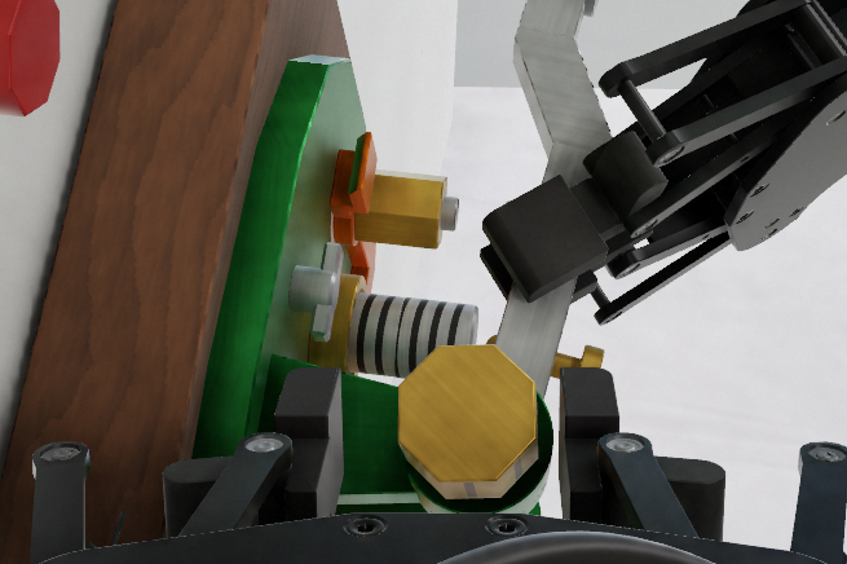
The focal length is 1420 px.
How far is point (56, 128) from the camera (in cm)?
22.7
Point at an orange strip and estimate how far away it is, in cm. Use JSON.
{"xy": [353, 180], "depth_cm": 26.9}
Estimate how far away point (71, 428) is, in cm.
21.6
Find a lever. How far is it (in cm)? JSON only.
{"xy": [545, 71], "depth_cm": 29.6}
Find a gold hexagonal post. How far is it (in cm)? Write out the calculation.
Pixel: (423, 212)
Edge pixels: (403, 245), (411, 173)
Size in pixels = √((411 − 403)² + (245 − 173)²) = 72 px
Physical size ≈ 1.5 cm
Distance = focal length × physical size / size in pixels = 1420 × 1.5 / 72 = 29.6 cm
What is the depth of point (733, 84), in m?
0.274
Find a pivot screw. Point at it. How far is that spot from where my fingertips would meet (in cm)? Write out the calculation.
Where the fingertips would meet: at (450, 426), depth ≈ 21.6 cm
Pivot screw: at (451, 401), depth ≈ 20.6 cm
Forward = object depth − fingertip depth = 20.6 − 21.6 = -1.0 cm
Right of the fingertips ≈ 0.1 cm
Down from the fingertips ≈ -0.5 cm
Distance = √(forward² + right² + down²) = √((-1.0)² + 0.1² + (-0.5)²) = 1.1 cm
